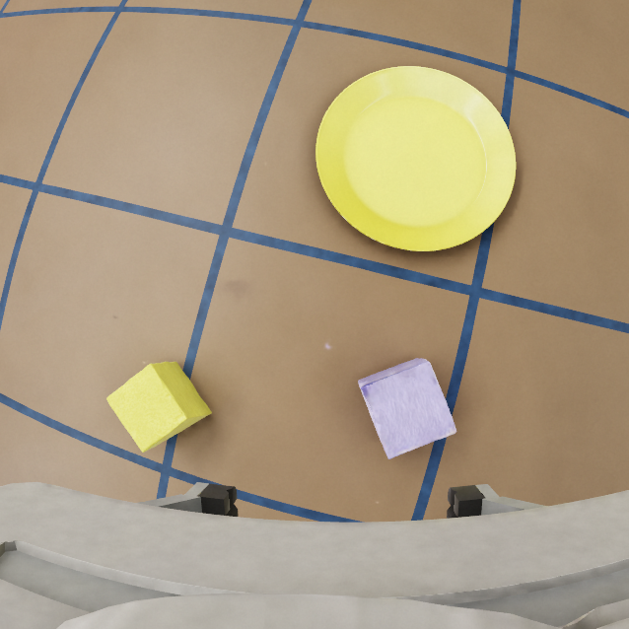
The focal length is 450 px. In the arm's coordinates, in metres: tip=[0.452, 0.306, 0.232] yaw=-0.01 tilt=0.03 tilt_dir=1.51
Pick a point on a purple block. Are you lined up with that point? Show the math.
Purple block: pixel (400, 404)
Going straight down, the gripper lands at: (346, 410)
Offset right in the image: about 0.041 m
Offset up in the image: about 0.014 m
Image right, in the arm's axes = (cos(yaw), sin(yaw)) = (cos(-0.01), sin(-0.01)) = (1.000, -0.010)
Image up, in the arm's axes = (-sin(yaw), cos(yaw)) = (0.010, 1.000)
Move = offset right * image right + offset up * image up = 0.041 * (1.000, -0.010) + 0.014 * (0.010, 1.000) = (0.041, 0.014) m
Target = tip + move = (0.452, 0.306) + (0.041, 0.014) = (0.493, 0.320) m
Length of the move = sqrt(0.041^2 + 0.014^2) = 0.043 m
Lined up (within 0.02 m)? 0.043 >= 0.02, so no
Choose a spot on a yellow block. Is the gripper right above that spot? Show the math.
Yellow block: pixel (172, 407)
Going straight down, the gripper lands at: (346, 410)
Offset right in the image: about -0.136 m
Offset up in the image: about 0.006 m
Image right, in the arm's axes = (cos(yaw), sin(yaw)) = (cos(-0.01), sin(-0.01)) = (1.000, -0.010)
Image up, in the arm's axes = (-sin(yaw), cos(yaw)) = (0.010, 1.000)
Move = offset right * image right + offset up * image up = -0.136 * (1.000, -0.010) + 0.006 * (0.010, 1.000) = (-0.136, 0.007) m
Target = tip + move = (0.452, 0.306) + (-0.136, 0.007) = (0.316, 0.313) m
Length of the move = sqrt((-0.136)^2 + 0.007^2) = 0.136 m
Lined up (within 0.02 m)? 0.136 >= 0.02, so no
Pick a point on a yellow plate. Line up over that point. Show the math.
Yellow plate: pixel (412, 143)
Going straight down, the gripper lands at: (346, 410)
Offset right in the image: about 0.062 m
Offset up in the image: about 0.246 m
Image right, in the arm's axes = (cos(yaw), sin(yaw)) = (cos(-0.01), sin(-0.01)) = (1.000, -0.010)
Image up, in the arm's axes = (-sin(yaw), cos(yaw)) = (0.010, 1.000)
Move = offset right * image right + offset up * image up = 0.062 * (1.000, -0.010) + 0.246 * (0.010, 1.000) = (0.064, 0.245) m
Target = tip + move = (0.452, 0.306) + (0.064, 0.245) = (0.516, 0.551) m
Length of the move = sqrt(0.064^2 + 0.245^2) = 0.253 m
Lined up before moving (within 0.02 m)? 0.253 >= 0.02, so no
